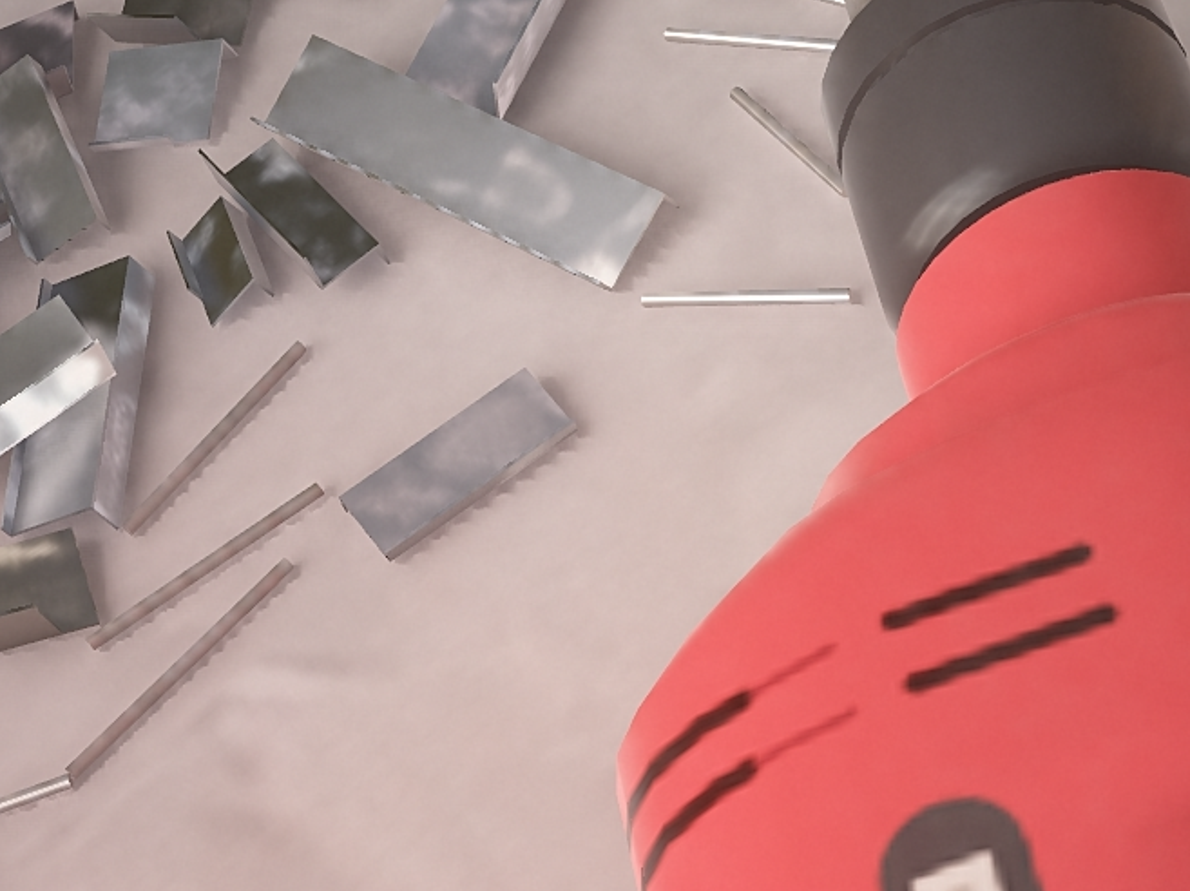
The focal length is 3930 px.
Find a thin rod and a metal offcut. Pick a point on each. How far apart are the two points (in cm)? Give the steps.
Thin rod: pixel (200, 448), depth ≈ 48.9 cm
Metal offcut: pixel (540, 189), depth ≈ 49.4 cm
Gap across the image ≈ 5.3 cm
Depth gap = 49.4 - 48.9 = 0.5 cm
Total distance = √(gap across the image² + depth gap²) = √(5.3² + 0.5²) = 5.3 cm
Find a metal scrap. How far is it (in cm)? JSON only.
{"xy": [4, 618], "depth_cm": 47.3}
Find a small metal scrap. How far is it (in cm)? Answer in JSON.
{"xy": [301, 236], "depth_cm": 50.3}
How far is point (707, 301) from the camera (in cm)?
47.9
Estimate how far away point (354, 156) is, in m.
0.508
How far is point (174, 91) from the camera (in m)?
0.529
